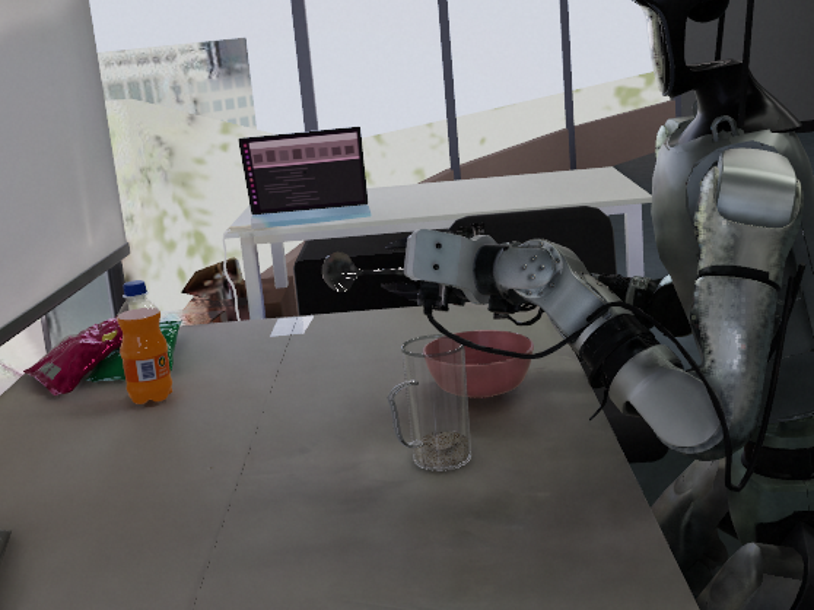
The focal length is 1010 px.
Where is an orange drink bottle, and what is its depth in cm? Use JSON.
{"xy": [148, 368], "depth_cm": 130.0}
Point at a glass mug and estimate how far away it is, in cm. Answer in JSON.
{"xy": [435, 410], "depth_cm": 101.8}
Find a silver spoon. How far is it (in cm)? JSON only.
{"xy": [340, 278], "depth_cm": 108.6}
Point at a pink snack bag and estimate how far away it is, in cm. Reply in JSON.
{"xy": [107, 336], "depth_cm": 148.8}
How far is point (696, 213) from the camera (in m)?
0.87
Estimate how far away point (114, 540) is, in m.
0.96
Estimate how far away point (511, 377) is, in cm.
118.3
